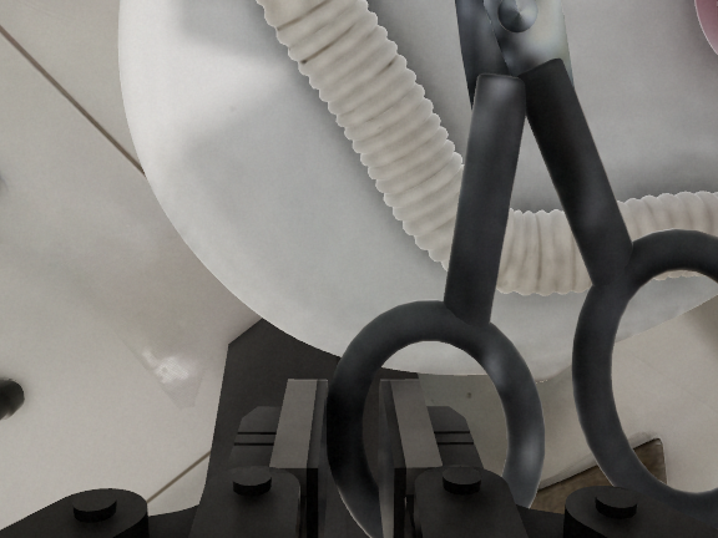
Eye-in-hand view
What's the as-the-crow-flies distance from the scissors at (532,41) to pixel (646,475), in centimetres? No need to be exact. 8 cm.
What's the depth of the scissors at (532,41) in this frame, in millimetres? 132 mm.
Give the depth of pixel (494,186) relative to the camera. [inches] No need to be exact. 5 in.
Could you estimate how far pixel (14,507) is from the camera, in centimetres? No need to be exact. 101 cm.
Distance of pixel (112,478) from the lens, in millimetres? 1001 mm.
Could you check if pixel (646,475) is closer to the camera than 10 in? Yes.
